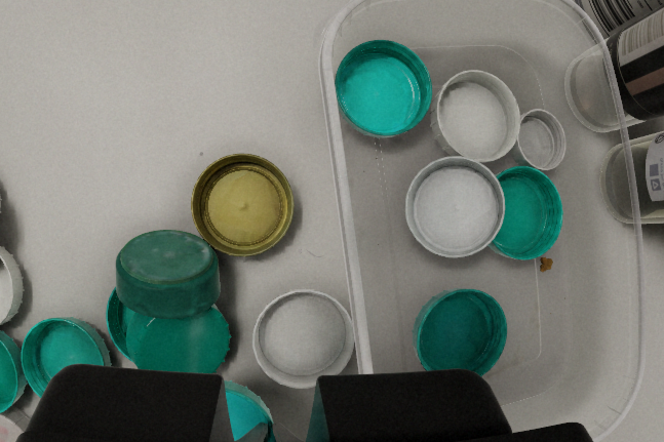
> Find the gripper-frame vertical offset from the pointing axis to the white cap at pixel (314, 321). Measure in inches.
Up: 0.4 inches
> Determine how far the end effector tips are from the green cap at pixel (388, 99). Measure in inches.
Roughly 5.5 inches
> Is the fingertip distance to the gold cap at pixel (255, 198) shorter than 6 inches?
Yes
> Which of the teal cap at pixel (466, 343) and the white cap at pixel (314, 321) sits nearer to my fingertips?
The white cap
